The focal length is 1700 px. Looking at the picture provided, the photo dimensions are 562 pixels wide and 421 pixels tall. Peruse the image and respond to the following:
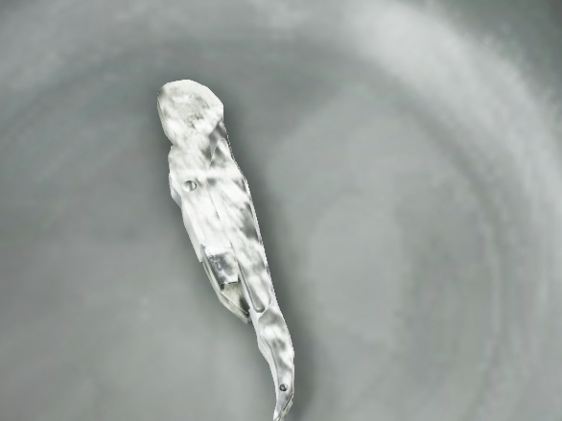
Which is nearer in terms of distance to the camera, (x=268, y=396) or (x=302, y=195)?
(x=268, y=396)

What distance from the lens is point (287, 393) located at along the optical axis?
1.519 feet

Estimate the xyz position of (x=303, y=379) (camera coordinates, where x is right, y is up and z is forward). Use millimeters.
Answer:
(6, -48, 481)

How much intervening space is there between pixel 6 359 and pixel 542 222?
164 mm

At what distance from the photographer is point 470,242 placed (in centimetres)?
51.0

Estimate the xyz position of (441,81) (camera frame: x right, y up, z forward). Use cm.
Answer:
(5.1, 4.1, 53.7)

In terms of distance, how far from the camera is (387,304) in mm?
496

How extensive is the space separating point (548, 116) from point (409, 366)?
93mm

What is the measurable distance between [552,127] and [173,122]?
0.116 metres

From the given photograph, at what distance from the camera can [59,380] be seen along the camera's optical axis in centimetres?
47.8

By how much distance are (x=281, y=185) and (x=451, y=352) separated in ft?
0.242

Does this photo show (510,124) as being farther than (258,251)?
Yes

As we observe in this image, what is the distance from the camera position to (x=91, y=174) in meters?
0.516

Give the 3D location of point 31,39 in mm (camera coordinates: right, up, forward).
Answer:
(-79, 54, 533)

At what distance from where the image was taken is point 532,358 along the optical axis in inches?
19.19

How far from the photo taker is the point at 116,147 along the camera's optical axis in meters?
0.522

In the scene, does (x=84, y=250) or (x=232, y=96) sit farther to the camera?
(x=232, y=96)

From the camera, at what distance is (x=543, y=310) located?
496 mm

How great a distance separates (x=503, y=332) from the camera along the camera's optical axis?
0.493m

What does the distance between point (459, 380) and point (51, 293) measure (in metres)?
0.121

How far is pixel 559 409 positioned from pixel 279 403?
7.9cm
